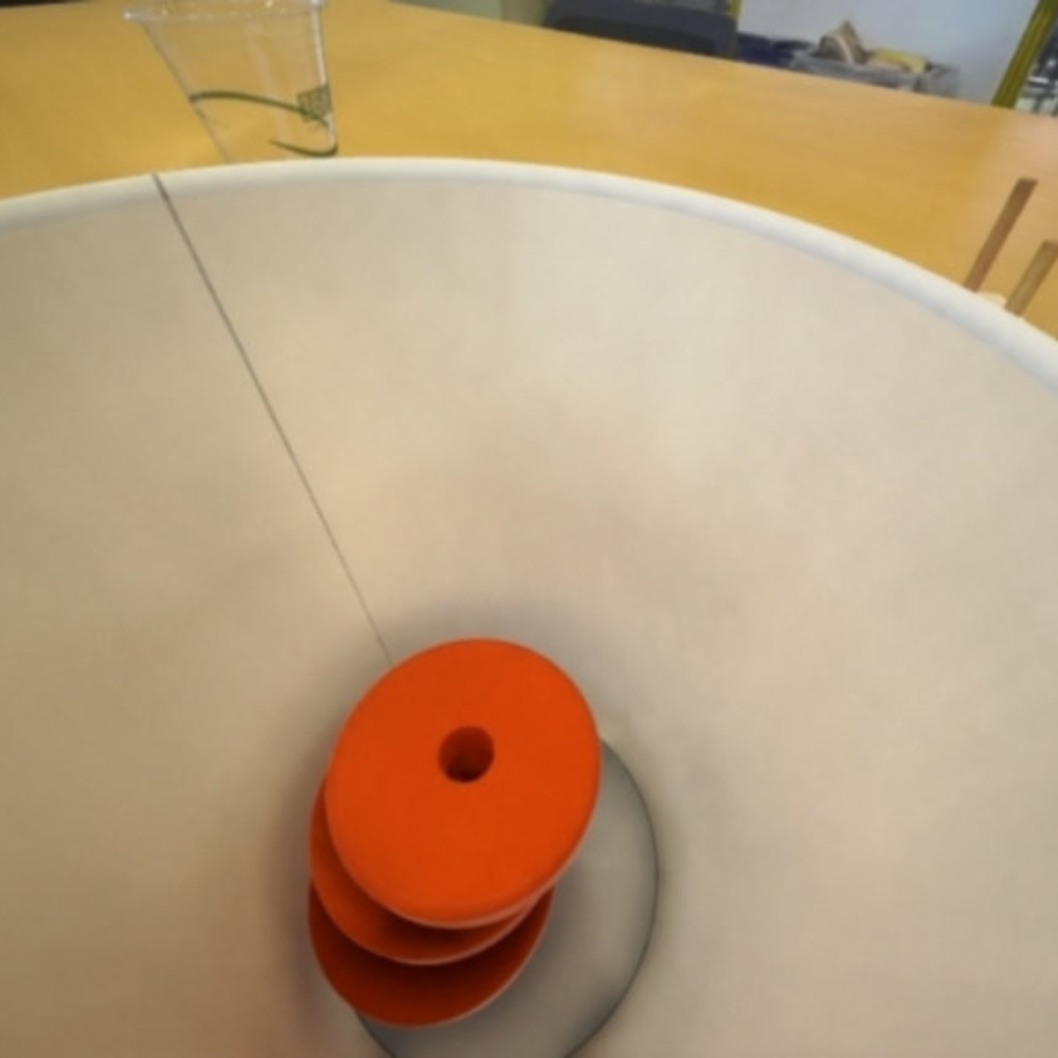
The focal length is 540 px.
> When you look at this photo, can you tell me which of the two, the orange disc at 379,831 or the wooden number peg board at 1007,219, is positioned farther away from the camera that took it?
The wooden number peg board.
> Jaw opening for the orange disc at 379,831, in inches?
1.4 in.
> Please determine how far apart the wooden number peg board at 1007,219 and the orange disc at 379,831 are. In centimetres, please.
30.8 cm.
